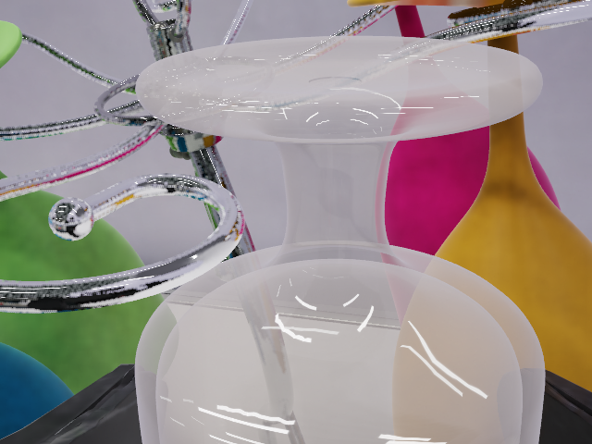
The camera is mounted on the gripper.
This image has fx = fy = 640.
**Question:** What is the distance between the camera and the silver wine glass rack at [69, 293] (centimetres)? Digits only.
**Answer:** 8.3

**Question:** what is distance of the spot at pixel [206, 216] to the camera
I need it in centimetres. Digits only.
**Answer:** 62.0

**Question:** For my depth test, please say which of the clear wine glass at [255, 343] and the spot at pixel [27, 67] is the farther object.
**Answer:** spot at pixel [27, 67]

**Question:** Compute the norm of the vector from the clear wine glass at [255, 343] to the silver wine glass rack at [69, 293]. I need it in centimetres. Digits only.
**Answer:** 2.7

**Question:** What's nearer the camera in this picture, the spot at pixel [513, 152] or the spot at pixel [28, 235]?
**Answer:** spot at pixel [513, 152]

**Question:** depth of the spot at pixel [530, 119]
I need it in centimetres. Digits only.
**Answer:** 45.7

